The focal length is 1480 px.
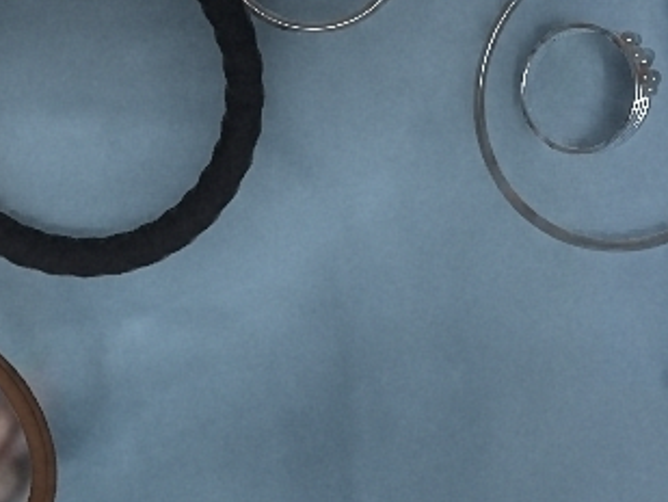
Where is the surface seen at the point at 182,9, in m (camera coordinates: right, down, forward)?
(-0.023, -0.037, 0.228)

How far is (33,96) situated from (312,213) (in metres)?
0.05

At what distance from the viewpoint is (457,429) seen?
218mm

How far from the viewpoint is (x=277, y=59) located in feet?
0.74

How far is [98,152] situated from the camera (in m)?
0.23

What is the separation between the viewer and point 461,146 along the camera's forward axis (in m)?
0.23

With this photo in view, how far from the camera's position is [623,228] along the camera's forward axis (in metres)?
0.22

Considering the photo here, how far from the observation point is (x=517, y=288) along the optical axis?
222mm

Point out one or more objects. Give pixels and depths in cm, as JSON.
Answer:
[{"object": "silver beaded ring", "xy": [625, 44], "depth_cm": 21.2}, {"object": "black hair tie", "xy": [65, 260], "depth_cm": 22.0}]

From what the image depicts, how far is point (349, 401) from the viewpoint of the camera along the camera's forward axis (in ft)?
0.75

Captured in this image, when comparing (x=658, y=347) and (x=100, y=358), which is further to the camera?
(x=100, y=358)

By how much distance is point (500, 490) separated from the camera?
0.21m

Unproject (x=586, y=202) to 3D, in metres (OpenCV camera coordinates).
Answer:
(0.038, -0.007, 0.223)

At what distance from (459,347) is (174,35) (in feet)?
0.21

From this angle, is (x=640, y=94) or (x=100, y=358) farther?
(x=100, y=358)

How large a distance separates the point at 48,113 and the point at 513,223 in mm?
73

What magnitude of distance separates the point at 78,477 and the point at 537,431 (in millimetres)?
70
